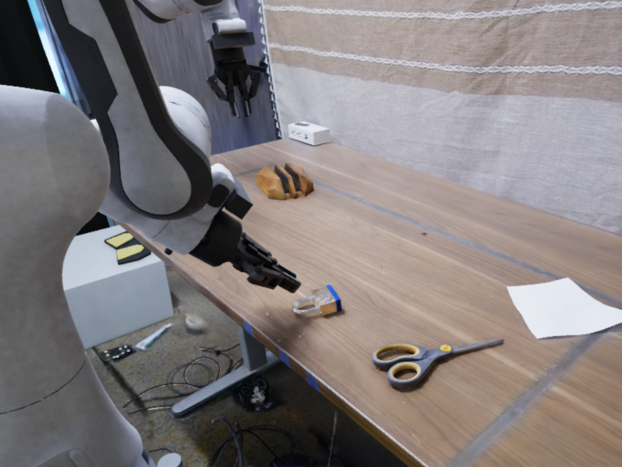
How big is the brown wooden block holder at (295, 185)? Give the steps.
Real size ≈ 14.0 cm
Edges: (258, 185), (310, 177)
Size in pixels = sqrt((310 - 258)^2 + (185 - 177)^2) = 53 px
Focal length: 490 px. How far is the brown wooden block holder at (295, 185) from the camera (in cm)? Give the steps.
Depth = focal length * real size / size in pixels = 490 * 14.0 / 53 = 129.4 cm
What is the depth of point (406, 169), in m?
1.400
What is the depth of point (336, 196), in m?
1.232
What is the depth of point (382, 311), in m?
0.811
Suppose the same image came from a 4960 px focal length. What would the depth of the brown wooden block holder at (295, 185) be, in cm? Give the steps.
Depth = focal length * real size / size in pixels = 4960 * 14.0 / 53 = 1310.2 cm
